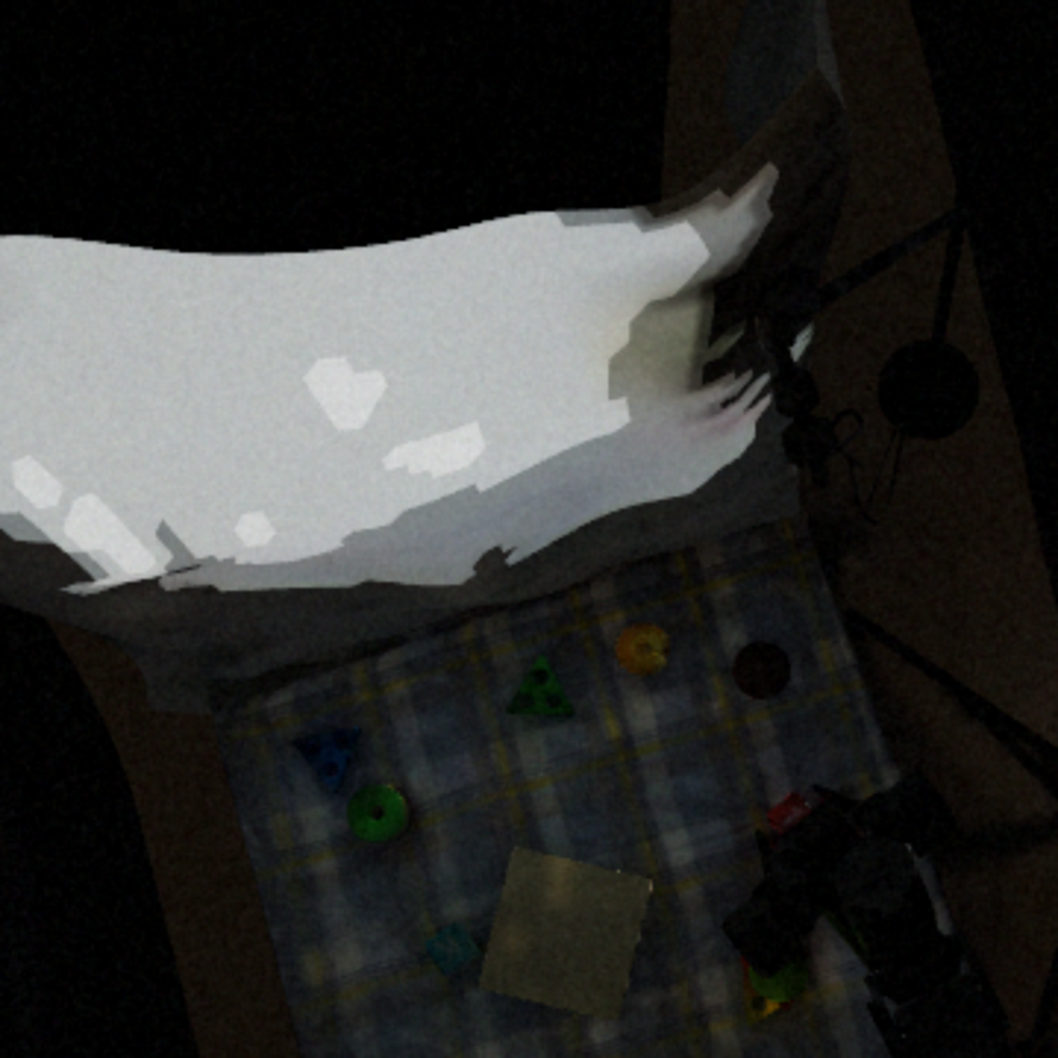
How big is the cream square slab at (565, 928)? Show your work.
Actual span ≈ 10.6 cm
Edges: (547, 1005), (582, 864)
Apparent span = √((582 − 547)² + (1005 − 864)²) = 145 px
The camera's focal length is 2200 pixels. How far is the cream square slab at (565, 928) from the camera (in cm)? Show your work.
Depth = focal length × actual span / apparent span = 2200 × 10.6 / 145 = 160.8 cm
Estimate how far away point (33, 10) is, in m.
1.37
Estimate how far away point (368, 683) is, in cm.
173.9
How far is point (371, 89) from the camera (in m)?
1.12
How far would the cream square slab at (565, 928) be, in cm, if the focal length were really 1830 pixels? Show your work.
Depth = focal length × actual span / apparent span = 1830 × 10.6 / 145 = 133.8 cm
